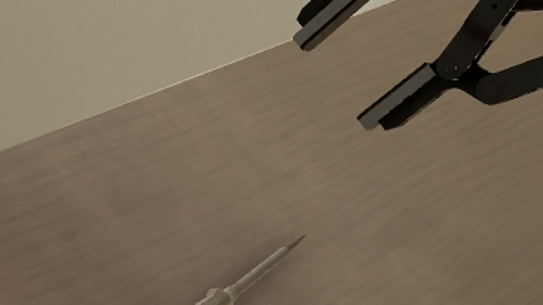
1. Check which of point (473,54) and point (374,3) is farther from the camera.
point (374,3)
2. Can you tell how far point (531,82) is from the camera? A rough figure will do. Spell it out.
sixty-three centimetres
3. From the camera, how far is point (348,5)? A rough figure will do. Spell it out.
sixty-five centimetres
4. Depth of point (314,24) from the viewer? A rough figure will do. Spell it out.
sixty-five centimetres
5. Determine whether point (531,76) is located at a distance greater than 36 centimetres from the camera.
yes
